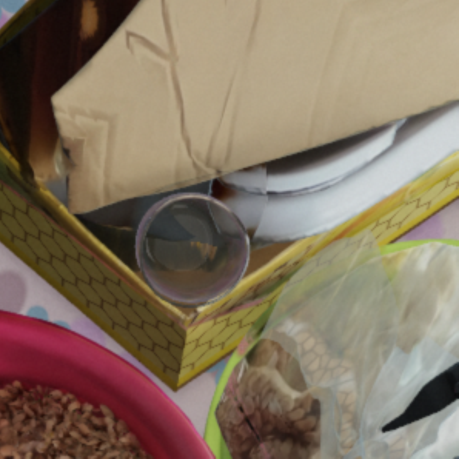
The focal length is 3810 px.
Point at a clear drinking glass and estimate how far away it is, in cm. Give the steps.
Position in the image: (205, 271)
Opposite edges: (135, 250), (249, 250)
Apparent size = 249 - 135 = 114 px
Physical size: about 8.8 cm
Distance from the camera = focal length * physical size / apparent size = 3810 * 8.8 / 114 = 294.1 cm
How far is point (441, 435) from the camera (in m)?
2.70
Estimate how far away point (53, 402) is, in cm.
278.0
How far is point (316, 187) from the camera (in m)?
2.80
